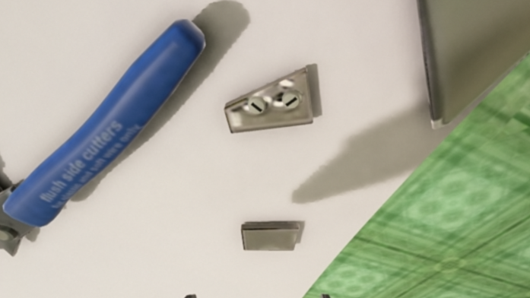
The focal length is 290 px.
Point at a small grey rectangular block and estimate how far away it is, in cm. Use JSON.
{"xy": [270, 232], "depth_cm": 11.5}
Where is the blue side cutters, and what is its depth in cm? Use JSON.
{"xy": [74, 160], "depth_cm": 7.9}
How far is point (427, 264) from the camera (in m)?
0.65
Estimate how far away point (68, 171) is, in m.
0.08
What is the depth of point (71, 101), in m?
0.08
